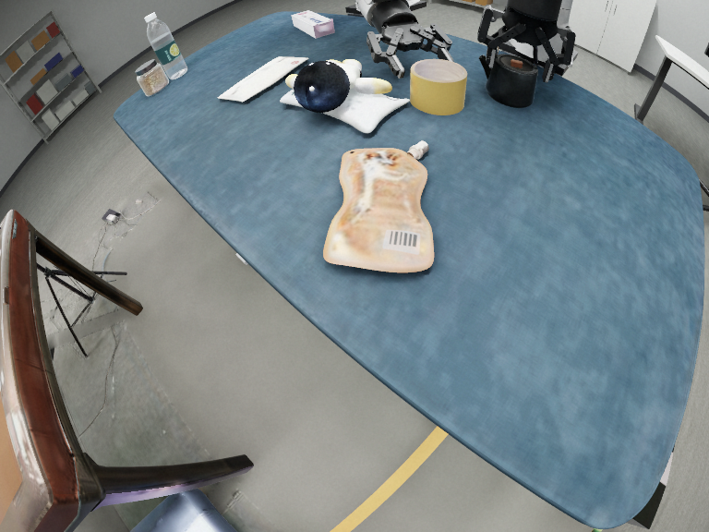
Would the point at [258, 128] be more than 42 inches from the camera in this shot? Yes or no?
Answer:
No
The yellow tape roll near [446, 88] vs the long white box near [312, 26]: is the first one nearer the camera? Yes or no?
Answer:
Yes
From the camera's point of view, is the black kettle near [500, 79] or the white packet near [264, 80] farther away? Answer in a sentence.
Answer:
The white packet is more distant.
